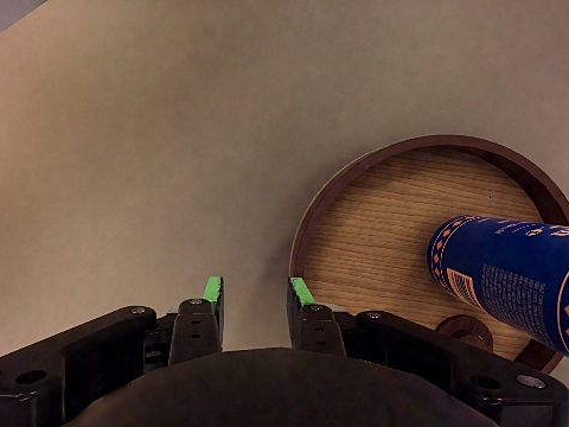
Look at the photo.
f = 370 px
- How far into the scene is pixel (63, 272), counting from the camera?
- 27.7 centimeters
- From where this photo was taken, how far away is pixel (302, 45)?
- 28.2 centimeters
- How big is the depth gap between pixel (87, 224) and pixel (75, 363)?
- 18.4 centimeters
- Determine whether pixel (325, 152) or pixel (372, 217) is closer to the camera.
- pixel (372, 217)
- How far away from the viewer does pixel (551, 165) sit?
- 30.6 centimeters
